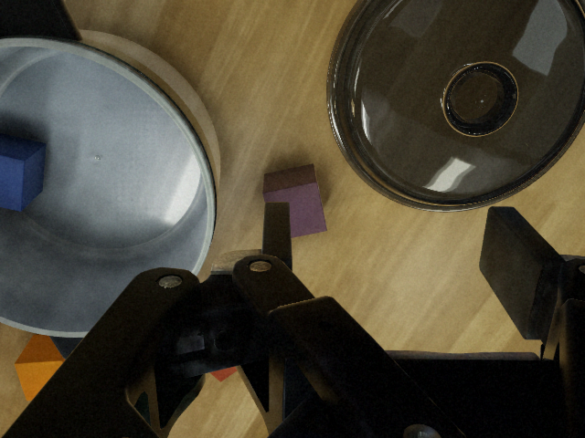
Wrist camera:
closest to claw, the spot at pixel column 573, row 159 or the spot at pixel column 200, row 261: spot at pixel column 200, row 261
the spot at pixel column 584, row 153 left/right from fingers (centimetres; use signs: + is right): 11.7
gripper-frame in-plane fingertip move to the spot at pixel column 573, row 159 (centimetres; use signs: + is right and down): (11.3, 1.5)
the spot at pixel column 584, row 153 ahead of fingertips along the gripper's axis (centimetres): 10.8
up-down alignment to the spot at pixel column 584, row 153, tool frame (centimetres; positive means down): 1.2
